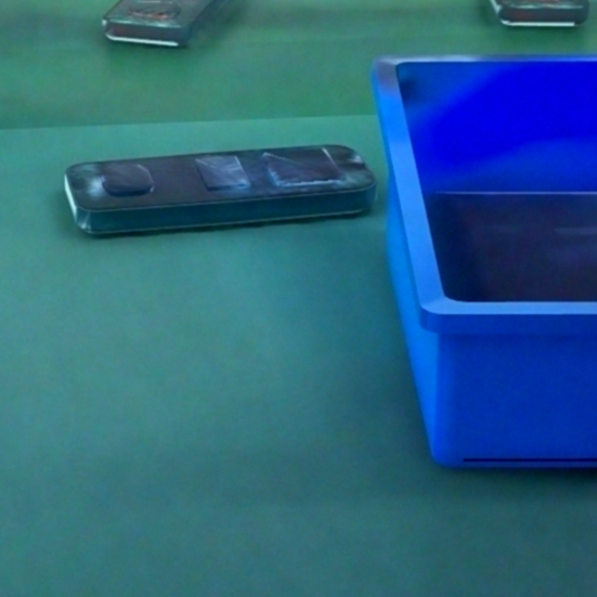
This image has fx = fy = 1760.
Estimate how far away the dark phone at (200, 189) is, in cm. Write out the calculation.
Real size ≈ 11.7 cm
Endpoints: (68, 199), (375, 176)
Size in the image = √((375 − 68)² + (199 − 176)²) = 308 px
Depth = focal length × real size / size in the image = 1760 × 11.7 / 308 = 66.9 cm
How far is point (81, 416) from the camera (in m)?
0.533
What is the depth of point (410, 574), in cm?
45.9
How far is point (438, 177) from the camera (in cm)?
62.6
